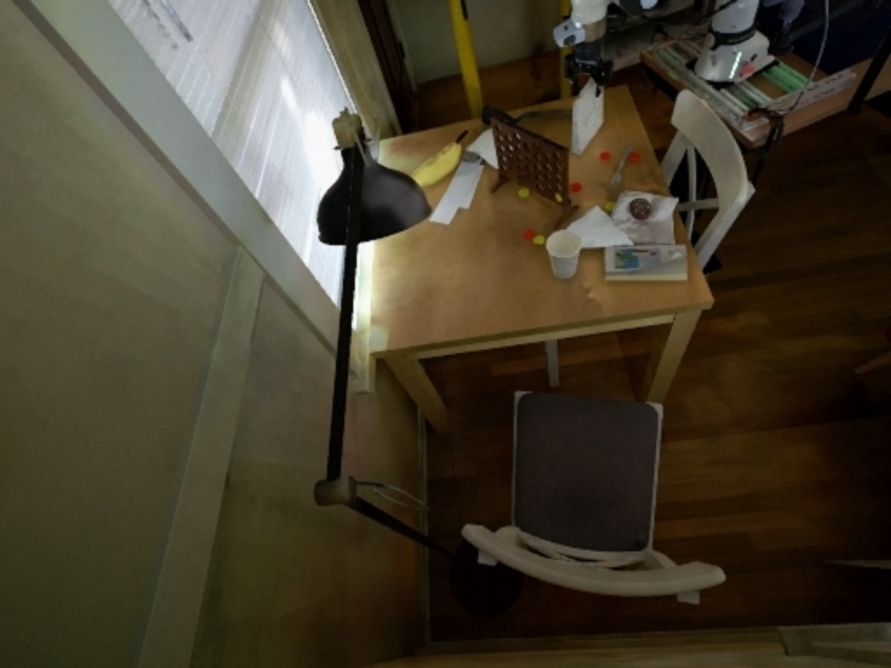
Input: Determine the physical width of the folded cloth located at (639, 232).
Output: About 16 centimetres
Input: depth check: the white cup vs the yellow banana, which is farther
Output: The yellow banana
